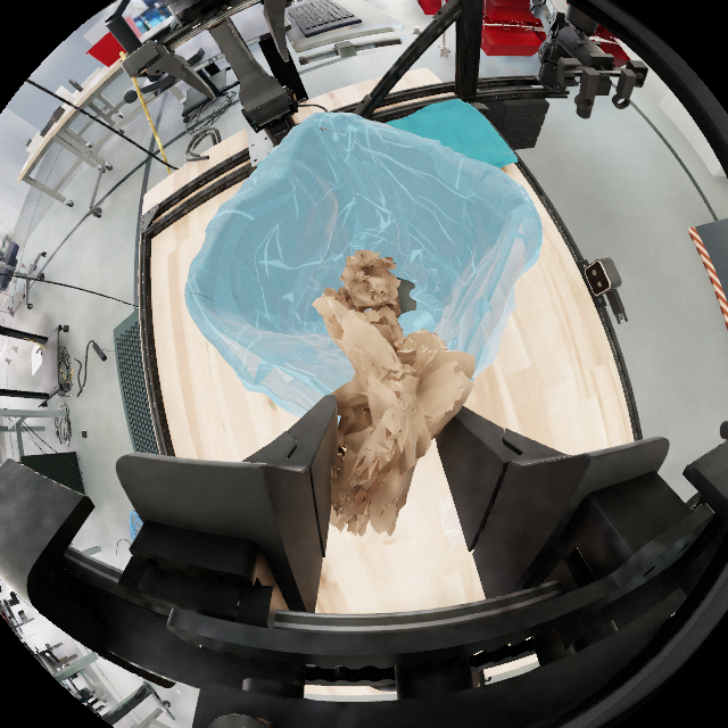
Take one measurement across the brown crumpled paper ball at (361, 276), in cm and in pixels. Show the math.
Real size ≈ 6.9 cm
Edges: (340, 276), (396, 278)
Apparent size = √((396 - 340)² + (278 - 276)²) = 56 px
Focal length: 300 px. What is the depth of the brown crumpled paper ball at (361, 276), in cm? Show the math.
Depth = focal length · real size / apparent size = 300 · 6.9 / 56 = 37.0 cm
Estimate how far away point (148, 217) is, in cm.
50.4
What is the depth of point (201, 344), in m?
0.457
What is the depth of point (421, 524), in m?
0.366
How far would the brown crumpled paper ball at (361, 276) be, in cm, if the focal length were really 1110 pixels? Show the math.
Depth = focal length · real size / apparent size = 1110 · 6.9 / 56 = 136.8 cm
